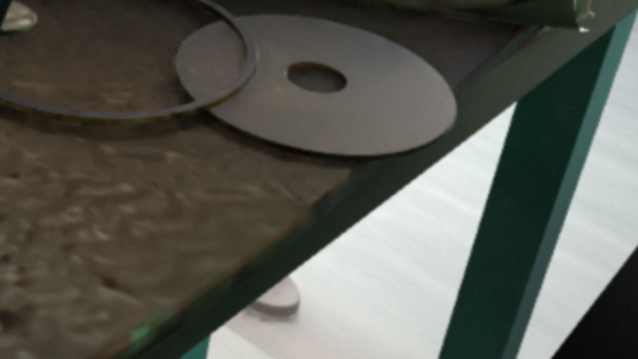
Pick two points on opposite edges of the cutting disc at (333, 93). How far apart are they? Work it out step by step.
Actual size ~ 6.0 cm
Edges: (257, 68), (448, 132)
Size in pixels = sqrt((448 - 257)**2 + (132 - 68)**2) = 201 px
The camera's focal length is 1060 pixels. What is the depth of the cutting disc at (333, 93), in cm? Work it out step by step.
Depth = focal length * actual size / size in pixels = 1060 * 6.0 / 201 = 31.6 cm
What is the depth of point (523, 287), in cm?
82.3
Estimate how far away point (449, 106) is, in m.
0.32
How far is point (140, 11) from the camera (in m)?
0.35
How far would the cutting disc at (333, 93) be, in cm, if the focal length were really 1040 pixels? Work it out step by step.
Depth = focal length * actual size / size in pixels = 1040 * 6.0 / 201 = 31.0 cm
